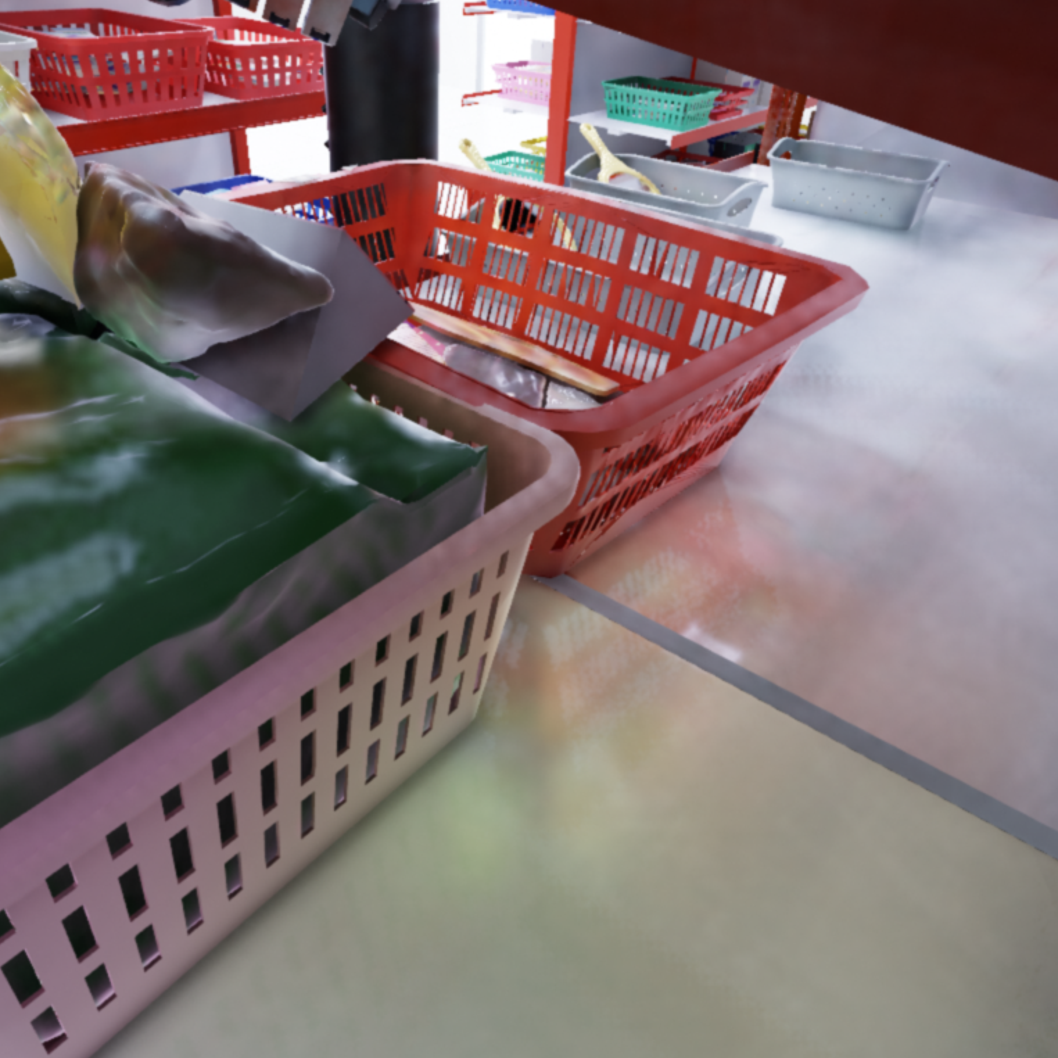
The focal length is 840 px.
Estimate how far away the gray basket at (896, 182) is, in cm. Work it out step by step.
Real span ≈ 18.3 cm
Edges: (771, 172), (931, 196)
Span in pixels = √((931 − 771)² + (196 − 172)²) = 162 px
Depth = focal length × real span / span in pixels = 840 × 18.3 / 162 = 94.9 cm
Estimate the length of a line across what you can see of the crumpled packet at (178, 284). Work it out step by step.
Real span ≈ 6.0 cm
Edges: (142, 350), (215, 219)
Span in pixels = √((215 − 142)² + (350 − 219)²) = 150 px
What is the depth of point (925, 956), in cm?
27.3
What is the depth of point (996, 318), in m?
0.75
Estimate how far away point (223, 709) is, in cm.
19.4
